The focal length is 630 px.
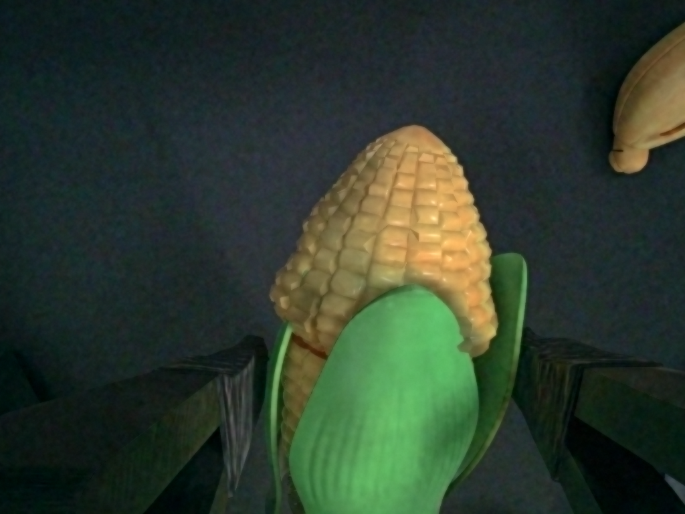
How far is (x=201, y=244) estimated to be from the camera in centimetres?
24.3

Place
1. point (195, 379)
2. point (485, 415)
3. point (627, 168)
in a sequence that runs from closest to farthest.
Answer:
1. point (195, 379)
2. point (485, 415)
3. point (627, 168)

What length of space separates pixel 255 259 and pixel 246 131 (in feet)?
0.16

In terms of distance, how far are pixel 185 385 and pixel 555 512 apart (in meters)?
0.23

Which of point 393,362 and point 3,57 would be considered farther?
point 3,57

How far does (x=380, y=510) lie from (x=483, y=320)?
3.8 cm

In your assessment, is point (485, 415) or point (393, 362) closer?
point (393, 362)

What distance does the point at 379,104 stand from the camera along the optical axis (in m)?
0.23

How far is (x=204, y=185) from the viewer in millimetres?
238

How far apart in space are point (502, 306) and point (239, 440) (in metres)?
0.06

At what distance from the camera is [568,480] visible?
10.8 centimetres

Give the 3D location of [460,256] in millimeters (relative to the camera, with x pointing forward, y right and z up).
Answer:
(106, 20, 0)

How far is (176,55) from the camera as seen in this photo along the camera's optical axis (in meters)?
0.23

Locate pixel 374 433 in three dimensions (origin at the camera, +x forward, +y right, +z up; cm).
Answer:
(10.1, 0.5, -2.8)

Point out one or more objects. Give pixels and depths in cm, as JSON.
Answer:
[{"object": "green husk leaf", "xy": [350, 460], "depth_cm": 10.4}]

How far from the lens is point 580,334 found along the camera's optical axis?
25.1cm

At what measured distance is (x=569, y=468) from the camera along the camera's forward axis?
108 millimetres

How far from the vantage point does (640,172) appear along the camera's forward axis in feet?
0.77
